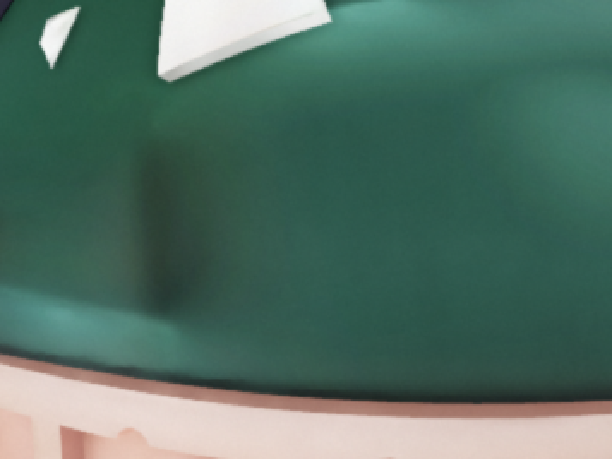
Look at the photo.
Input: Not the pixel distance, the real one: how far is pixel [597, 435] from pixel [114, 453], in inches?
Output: 7.6
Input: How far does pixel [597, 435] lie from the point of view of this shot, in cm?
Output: 12.2
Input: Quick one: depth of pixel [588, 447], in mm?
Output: 122
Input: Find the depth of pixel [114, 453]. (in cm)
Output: 17.4
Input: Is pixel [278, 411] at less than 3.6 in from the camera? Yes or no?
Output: No.
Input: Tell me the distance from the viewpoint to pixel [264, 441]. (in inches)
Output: 5.8
